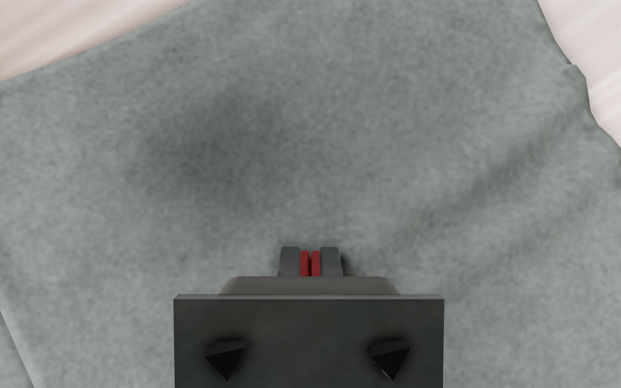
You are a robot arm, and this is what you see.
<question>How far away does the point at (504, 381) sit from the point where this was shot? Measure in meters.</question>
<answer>About 0.15 meters</answer>
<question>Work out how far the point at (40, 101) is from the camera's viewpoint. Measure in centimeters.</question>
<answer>About 16 centimeters</answer>
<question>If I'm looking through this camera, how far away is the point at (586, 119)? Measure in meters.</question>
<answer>About 0.15 meters</answer>
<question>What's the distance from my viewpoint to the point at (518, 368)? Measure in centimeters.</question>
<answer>About 15 centimeters</answer>
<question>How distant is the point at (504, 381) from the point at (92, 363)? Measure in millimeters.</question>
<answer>About 117 millimeters</answer>
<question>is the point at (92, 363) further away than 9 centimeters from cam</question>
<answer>Yep</answer>
